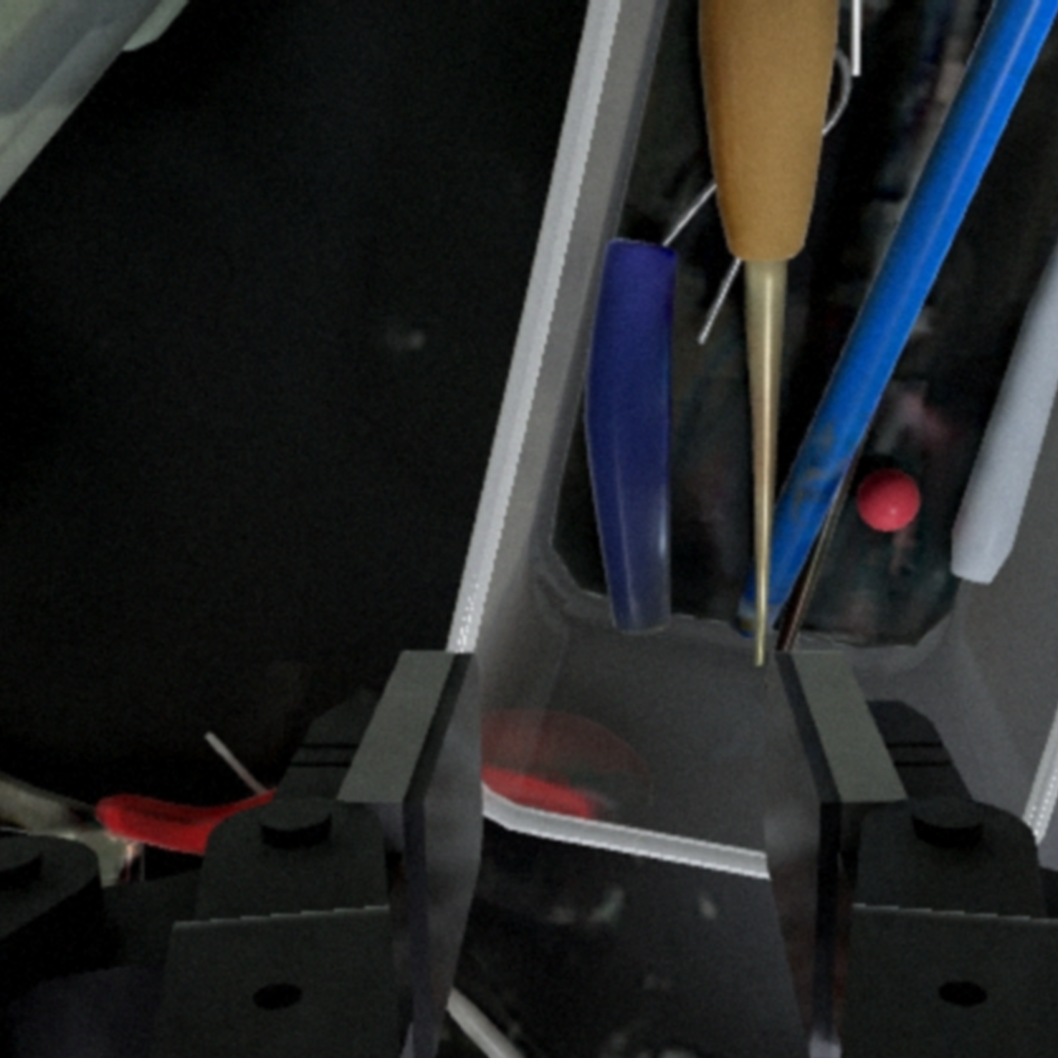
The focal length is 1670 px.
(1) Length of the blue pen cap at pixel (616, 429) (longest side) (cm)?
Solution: around 5.5 cm
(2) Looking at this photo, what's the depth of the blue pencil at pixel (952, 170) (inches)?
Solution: Looks like 8.0 in.
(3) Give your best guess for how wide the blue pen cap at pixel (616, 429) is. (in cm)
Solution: roughly 1.2 cm
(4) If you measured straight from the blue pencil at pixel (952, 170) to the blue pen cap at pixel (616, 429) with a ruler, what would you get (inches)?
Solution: Around 2.2 in, point to point.
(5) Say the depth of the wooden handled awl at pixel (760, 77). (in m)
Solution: Its depth is about 0.211 m.
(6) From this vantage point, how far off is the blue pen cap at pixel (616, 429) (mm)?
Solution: Somewhere near 229 mm.
